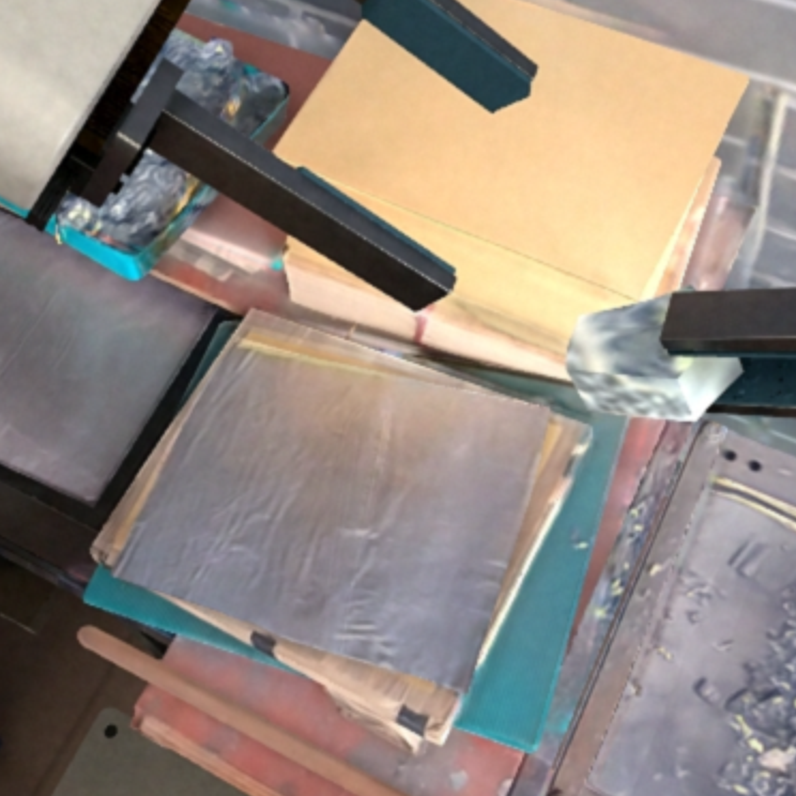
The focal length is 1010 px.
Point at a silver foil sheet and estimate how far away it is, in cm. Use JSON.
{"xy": [281, 493], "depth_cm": 67.8}
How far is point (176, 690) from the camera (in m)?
0.657
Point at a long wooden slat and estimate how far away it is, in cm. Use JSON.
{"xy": [148, 672], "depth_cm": 66.4}
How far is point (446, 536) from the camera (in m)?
0.633
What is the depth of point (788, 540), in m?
0.705
